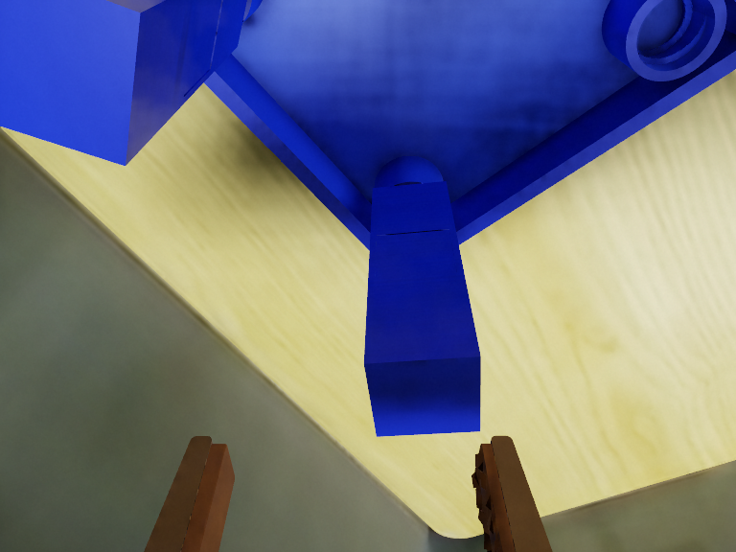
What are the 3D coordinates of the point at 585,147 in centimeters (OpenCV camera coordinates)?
(8.3, -4.9, 20.4)

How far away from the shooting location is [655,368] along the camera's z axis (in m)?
0.312

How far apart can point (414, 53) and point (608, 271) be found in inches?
5.86

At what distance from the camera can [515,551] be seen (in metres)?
0.091

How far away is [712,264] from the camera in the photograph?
26.9cm

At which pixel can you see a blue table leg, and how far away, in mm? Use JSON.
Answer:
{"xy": [428, 337], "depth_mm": 141}

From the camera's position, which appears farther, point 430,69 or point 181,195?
point 181,195

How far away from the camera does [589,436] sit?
0.350m

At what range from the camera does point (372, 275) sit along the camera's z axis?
0.167m

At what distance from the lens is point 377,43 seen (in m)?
0.207

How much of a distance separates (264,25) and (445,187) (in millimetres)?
93

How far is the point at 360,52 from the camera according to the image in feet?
0.687

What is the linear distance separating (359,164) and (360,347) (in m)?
0.116

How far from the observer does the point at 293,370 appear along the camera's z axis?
1.056ft

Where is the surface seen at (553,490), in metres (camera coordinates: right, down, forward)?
(0.134, 0.155, 0.386)

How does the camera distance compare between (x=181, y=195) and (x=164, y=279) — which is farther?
(x=164, y=279)

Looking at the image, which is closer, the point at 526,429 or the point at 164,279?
the point at 164,279

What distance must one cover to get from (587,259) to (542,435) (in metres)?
0.140
